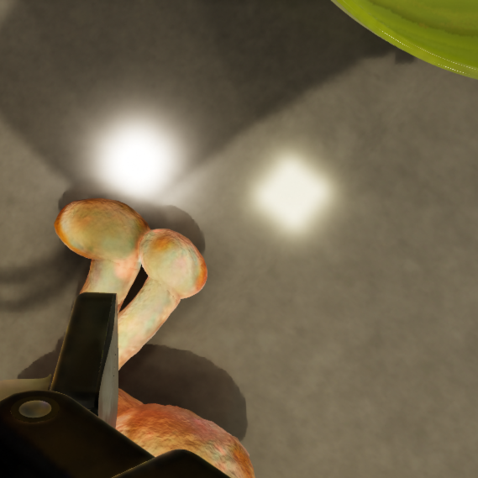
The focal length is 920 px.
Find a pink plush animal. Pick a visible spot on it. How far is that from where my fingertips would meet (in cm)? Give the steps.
Where the fingertips would meet: at (353, 315), depth ≈ 17.0 cm
Pink plush animal: at (111, 237), depth ≈ 32.9 cm
Forward = object depth - fingertip depth = 32.9 - 17.0 = 15.9 cm
Right of the fingertips ≈ -5.6 cm
Down from the fingertips ≈ -1.5 cm
Straight-line distance = sqrt(forward^2 + right^2 + down^2) = sqrt(15.9^2 + (-5.6)^2 + (-1.5)^2) = 16.9 cm
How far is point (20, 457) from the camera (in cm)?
10.3
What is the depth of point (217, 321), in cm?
37.0
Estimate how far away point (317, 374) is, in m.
0.378
